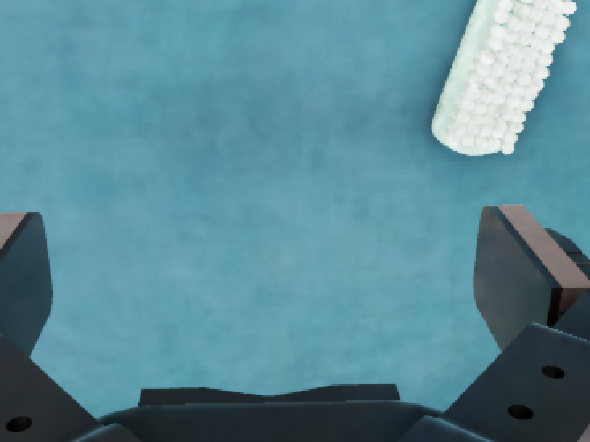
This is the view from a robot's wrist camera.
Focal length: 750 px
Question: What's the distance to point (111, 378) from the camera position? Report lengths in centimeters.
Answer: 38.8 cm.

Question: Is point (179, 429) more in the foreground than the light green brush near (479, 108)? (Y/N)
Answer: Y.

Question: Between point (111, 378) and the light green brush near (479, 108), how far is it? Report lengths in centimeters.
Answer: 22.8 cm.

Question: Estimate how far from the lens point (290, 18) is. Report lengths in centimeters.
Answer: 30.5 cm.

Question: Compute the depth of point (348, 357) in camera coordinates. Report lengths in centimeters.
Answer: 38.3 cm.

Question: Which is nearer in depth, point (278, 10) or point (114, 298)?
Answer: Point (278, 10).

